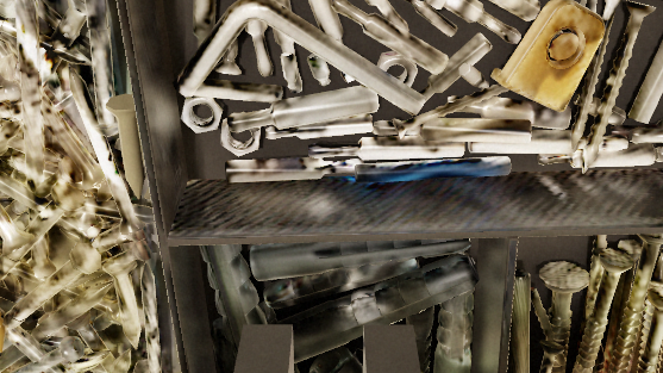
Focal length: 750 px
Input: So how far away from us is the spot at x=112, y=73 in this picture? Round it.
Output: I'd estimate 5 in.
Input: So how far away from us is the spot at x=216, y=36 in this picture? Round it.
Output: I'd estimate 5 in.
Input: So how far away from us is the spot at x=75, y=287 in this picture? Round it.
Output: I'd estimate 6 in.
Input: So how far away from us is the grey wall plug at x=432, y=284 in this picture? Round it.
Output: I'd estimate 6 in.
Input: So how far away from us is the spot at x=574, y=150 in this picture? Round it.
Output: I'd estimate 5 in.
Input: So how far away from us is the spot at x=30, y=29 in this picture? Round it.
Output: I'd estimate 5 in.
